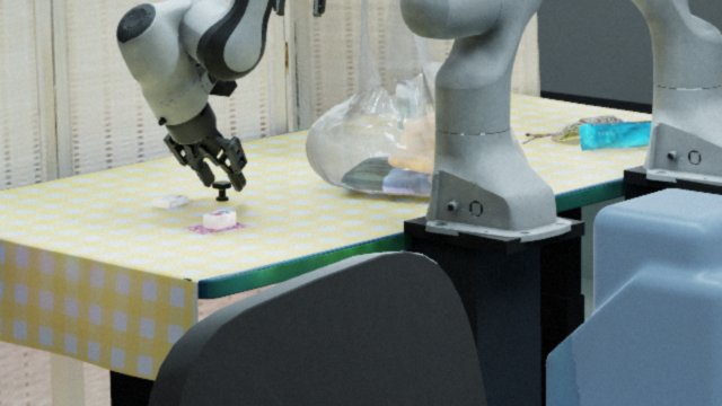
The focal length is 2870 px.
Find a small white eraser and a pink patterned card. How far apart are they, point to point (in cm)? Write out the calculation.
Small white eraser: pixel (172, 200), depth: about 440.1 cm
Pink patterned card: pixel (240, 226), depth: about 425.7 cm
Gap across the image: about 11.8 cm
Depth gap = 440.1 - 425.7 = 14.4 cm
Straight-line distance = sqrt(gap across the image^2 + depth gap^2) = sqrt(11.8^2 + 14.4^2) = 18.6 cm
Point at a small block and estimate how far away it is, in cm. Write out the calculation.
Position in the image: (216, 223)
Opposite edges: (203, 219), (235, 219)
Size in the image = 235 - 203 = 32 px
Real size: about 4.9 cm
Distance = focal length * real size / size in the image = 2870 * 4.9 / 32 = 439.5 cm
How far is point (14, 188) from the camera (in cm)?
455.6
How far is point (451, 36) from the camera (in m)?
4.09
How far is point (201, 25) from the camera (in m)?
4.22
